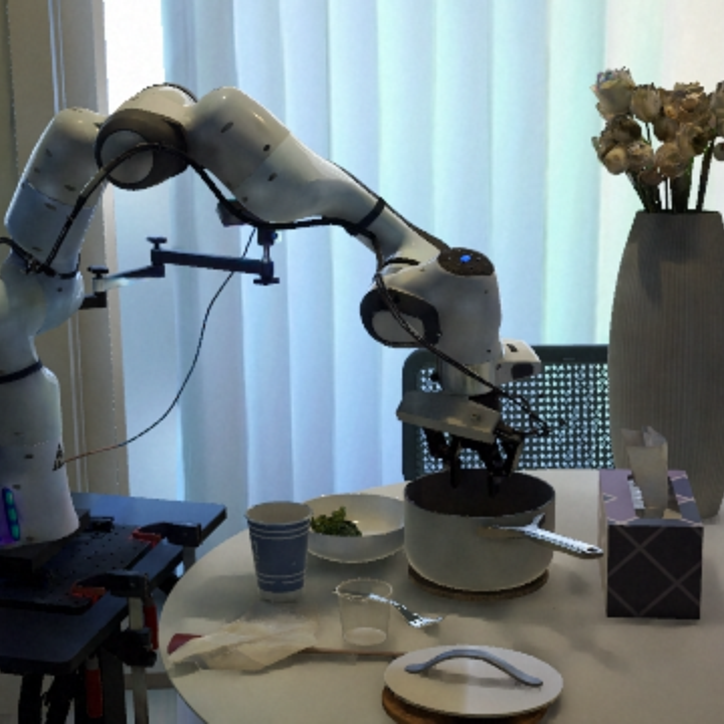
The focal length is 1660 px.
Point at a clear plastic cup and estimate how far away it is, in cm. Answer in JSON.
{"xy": [363, 594], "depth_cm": 209.3}
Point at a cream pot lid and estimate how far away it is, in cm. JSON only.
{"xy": [463, 668], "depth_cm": 193.6}
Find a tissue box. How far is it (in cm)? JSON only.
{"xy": [634, 574], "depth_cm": 207.4}
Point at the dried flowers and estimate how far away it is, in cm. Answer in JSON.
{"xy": [682, 139], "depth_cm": 225.9}
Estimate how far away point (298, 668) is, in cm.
199.4
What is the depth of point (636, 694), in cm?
188.7
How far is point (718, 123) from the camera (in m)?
2.242
